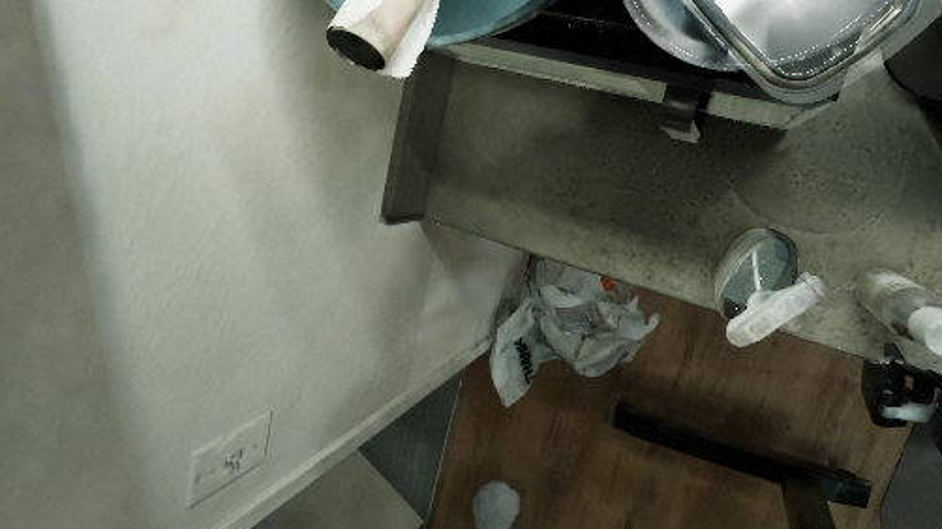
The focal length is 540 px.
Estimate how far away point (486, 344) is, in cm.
138.7
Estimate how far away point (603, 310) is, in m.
1.310
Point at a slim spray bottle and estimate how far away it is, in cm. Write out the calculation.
Location: (897, 308)
Endpoints: (882, 322), (916, 283)
Size in pixels = sqrt((916 - 882)^2 + (322 - 283)^2) = 52 px
True size ≈ 5.3 cm
Distance from the camera = focal length * true size / size in pixels = 540 * 5.3 / 52 = 55.0 cm
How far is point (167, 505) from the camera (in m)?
0.575
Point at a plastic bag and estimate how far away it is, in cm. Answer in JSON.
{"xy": [608, 321], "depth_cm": 130.5}
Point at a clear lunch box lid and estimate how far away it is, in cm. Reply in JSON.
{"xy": [811, 4], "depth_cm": 40.1}
